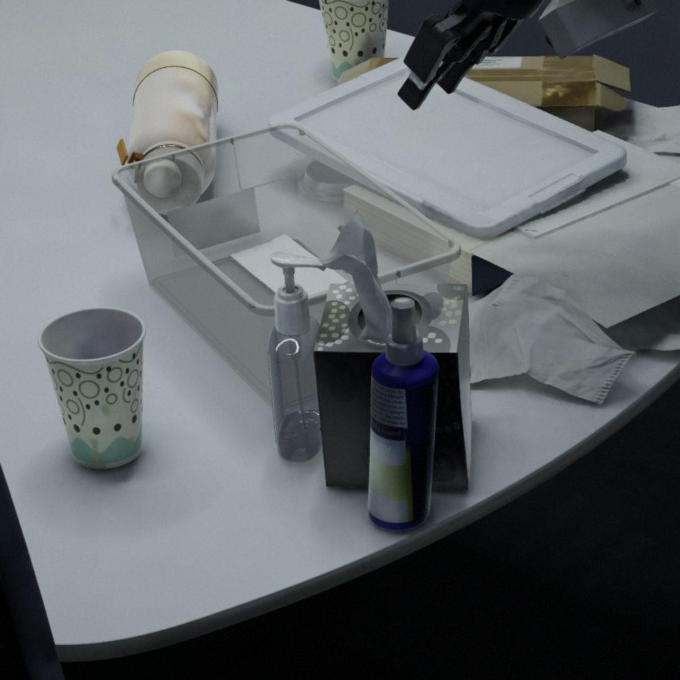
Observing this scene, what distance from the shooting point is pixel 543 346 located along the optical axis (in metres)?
1.787

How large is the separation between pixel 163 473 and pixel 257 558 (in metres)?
0.149

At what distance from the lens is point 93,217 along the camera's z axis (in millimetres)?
2115

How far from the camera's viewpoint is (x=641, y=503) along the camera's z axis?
2.873 m

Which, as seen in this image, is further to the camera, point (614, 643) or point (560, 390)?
point (614, 643)

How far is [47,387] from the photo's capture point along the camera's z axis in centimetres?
182.9

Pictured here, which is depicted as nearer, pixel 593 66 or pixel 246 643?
pixel 593 66

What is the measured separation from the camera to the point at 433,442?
1.591 meters

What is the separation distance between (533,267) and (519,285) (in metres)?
0.034

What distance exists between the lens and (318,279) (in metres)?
1.962

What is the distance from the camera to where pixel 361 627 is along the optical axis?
8.748ft

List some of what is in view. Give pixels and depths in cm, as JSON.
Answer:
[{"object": "tissue", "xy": [354, 252], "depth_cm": 160.7}, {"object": "cream flask", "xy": [169, 93], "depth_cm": 215.3}, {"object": "blue spray bottle", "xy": [408, 464], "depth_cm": 157.9}, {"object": "paper cup", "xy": [80, 348], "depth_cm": 172.5}]

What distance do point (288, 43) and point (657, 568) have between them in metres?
0.854

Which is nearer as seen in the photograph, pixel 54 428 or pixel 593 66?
pixel 54 428

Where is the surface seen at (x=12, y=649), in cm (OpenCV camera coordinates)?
(-19.0, 17.9, 119.8)

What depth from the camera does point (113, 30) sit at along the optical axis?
2561 millimetres

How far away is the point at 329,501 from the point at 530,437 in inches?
7.28

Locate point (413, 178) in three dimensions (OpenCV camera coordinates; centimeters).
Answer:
(7.1, -15.7, 201.2)
